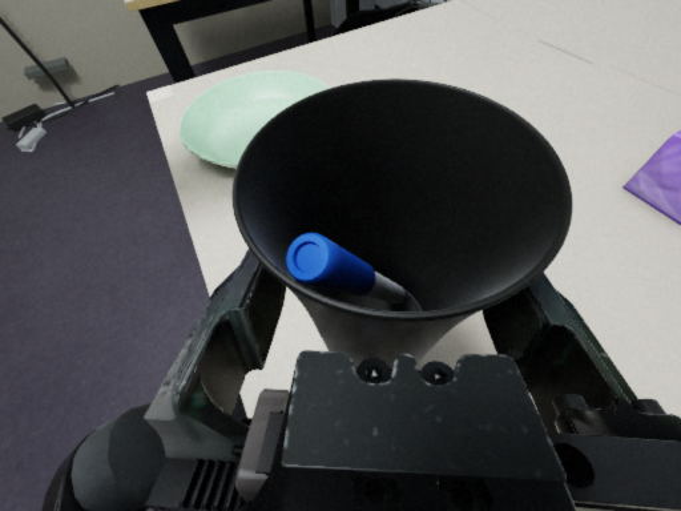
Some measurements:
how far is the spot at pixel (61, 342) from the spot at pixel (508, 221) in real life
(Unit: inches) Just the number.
57.8
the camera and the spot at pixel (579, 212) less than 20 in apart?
Yes
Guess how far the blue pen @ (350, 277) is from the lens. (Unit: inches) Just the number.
3.3
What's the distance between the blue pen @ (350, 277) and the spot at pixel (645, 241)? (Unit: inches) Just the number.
12.7
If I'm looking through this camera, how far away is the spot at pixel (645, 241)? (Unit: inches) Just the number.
10.5
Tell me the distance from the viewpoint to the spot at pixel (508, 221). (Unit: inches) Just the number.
3.6
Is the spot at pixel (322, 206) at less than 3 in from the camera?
No
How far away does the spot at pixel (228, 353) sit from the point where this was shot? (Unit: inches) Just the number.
3.2
